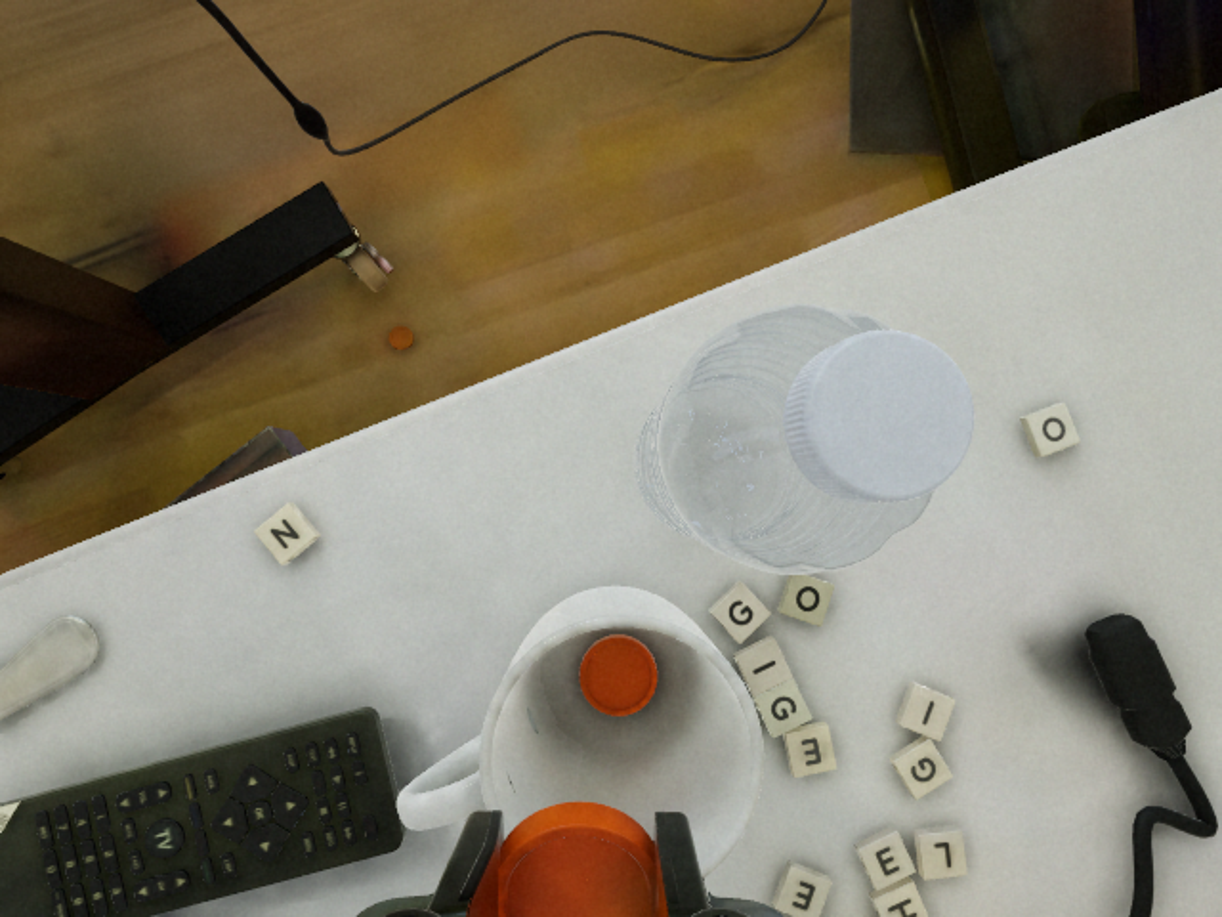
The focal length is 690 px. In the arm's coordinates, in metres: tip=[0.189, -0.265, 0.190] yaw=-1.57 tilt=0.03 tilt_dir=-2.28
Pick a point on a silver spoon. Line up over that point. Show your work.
Silver spoon: at (71, 637)
Going straight down, the gripper lands at: (587, 668)
Offset right in the picture ≈ -0.216 m
Offset up in the picture ≈ 0.013 m
Picture right, in the arm's axes = (cos(yaw), sin(yaw)) = (cos(-1.57), sin(-1.57)) = (0.001, -1.000)
Picture up, in the arm's axes = (-sin(yaw), cos(yaw)) = (1.000, 0.001)
Move = offset right · picture right + offset up · picture up = -0.216 · (0.001, -1.000) + 0.013 · (1.000, 0.001) = (0.013, 0.216) m
Target = tip + move = (0.189, -0.265) + (0.013, 0.216) = (0.202, -0.049) m
Distance to move = √(0.013² + 0.216²) = 0.216 m
Lined up before moving (within 0.02 m)? 0.216 ≥ 0.02, so no
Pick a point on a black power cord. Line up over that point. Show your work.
Black power cord: at (1158, 723)
Going straight down, the gripper lands at: (587, 668)
Offset right in the picture ≈ 0.235 m
Offset up in the picture ≈ -0.023 m
Picture right, in the arm's axes = (cos(yaw), sin(yaw)) = (cos(-1.57), sin(-1.57)) = (0.001, -1.000)
Picture up, in the arm's axes = (-sin(yaw), cos(yaw)) = (1.000, 0.001)
Move = offset right · picture right + offset up · picture up = 0.235 · (0.001, -1.000) + (-0.023) · (1.000, 0.001) = (-0.023, -0.235) m
Target = tip + move = (0.189, -0.265) + (-0.023, -0.235) = (0.166, -0.500) m
Distance to move = √((-0.023)² + (-0.235)²) = 0.236 m
Lined up before moving (within 0.02 m)? 0.236 ≥ 0.02, so no
